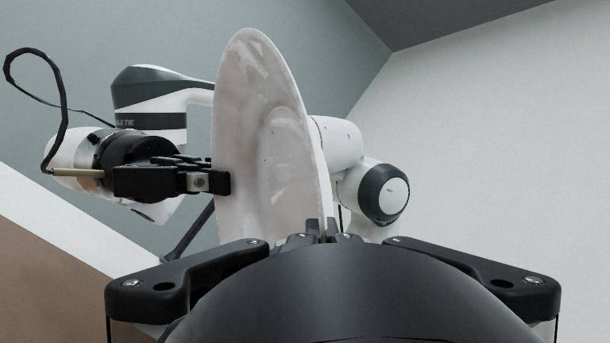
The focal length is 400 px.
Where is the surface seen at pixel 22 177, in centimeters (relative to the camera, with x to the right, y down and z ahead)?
(-89.2, 1.9, 127.1)

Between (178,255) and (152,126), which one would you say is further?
(178,255)

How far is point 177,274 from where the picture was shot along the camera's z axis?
11.8 cm

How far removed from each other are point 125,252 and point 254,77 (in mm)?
1172

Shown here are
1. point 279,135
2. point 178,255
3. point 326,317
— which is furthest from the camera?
point 178,255

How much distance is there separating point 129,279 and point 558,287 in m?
0.118

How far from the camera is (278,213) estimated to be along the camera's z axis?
0.301 meters

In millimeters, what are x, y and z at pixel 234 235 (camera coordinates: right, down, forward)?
(-62, 56, 355)

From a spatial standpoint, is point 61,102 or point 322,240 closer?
point 322,240

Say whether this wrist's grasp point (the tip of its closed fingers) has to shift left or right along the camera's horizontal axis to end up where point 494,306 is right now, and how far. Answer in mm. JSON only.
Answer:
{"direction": "right", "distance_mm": 18}

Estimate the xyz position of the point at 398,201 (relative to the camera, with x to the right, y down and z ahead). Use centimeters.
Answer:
(16.4, 5.2, 70.8)

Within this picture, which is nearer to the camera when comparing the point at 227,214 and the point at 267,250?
the point at 267,250

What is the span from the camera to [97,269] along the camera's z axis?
983 mm

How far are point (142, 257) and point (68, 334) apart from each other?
2.348 feet

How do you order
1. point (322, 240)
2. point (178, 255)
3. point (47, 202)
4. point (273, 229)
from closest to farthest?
point (322, 240) → point (273, 229) → point (47, 202) → point (178, 255)

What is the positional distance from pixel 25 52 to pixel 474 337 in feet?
1.339

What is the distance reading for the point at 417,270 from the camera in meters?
0.058

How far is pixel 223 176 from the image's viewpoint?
0.349 m

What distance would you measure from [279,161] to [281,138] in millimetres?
18

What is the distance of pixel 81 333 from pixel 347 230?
1.679 ft

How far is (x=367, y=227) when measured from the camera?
792 mm

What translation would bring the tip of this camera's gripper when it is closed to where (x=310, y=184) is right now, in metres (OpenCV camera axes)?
(-0.004, -0.025, 0.044)

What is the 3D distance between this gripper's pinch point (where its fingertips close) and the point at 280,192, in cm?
9.7

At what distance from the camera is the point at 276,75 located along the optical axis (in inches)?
9.18

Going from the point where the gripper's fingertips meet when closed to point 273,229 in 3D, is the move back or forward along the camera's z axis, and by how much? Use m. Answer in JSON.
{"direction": "forward", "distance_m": 0.114}

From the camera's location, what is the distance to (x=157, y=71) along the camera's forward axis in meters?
0.552

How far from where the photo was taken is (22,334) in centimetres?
57.1
